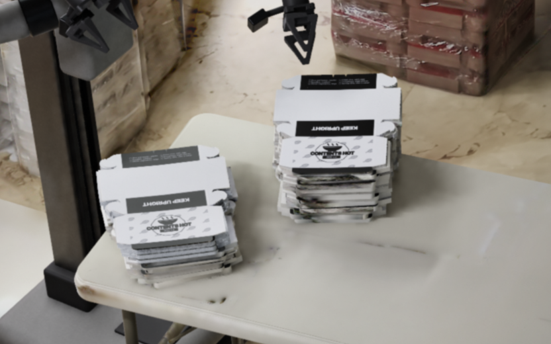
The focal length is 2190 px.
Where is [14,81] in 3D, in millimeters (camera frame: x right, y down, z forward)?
(-684, -237, 5745)

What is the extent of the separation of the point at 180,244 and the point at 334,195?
0.35 m

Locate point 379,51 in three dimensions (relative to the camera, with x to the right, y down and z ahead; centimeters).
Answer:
(29.2, -33.9, 613.6)

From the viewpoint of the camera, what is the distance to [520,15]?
20.221 feet

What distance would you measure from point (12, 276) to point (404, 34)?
1307 millimetres

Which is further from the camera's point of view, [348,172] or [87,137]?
[87,137]

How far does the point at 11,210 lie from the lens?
5.80 m

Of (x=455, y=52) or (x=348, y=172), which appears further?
(x=455, y=52)

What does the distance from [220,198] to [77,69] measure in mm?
480

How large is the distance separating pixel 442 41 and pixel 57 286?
144.6cm

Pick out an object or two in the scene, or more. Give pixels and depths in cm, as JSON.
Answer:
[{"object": "flattened cardboard box", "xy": [328, 116], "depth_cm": 453.5}]

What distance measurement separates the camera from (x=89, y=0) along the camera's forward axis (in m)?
4.22

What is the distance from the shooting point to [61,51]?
4.66 m

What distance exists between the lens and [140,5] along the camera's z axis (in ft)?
19.66

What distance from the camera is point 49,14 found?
4399mm

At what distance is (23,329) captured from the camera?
16.790 ft

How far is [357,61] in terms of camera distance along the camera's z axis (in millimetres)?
6202
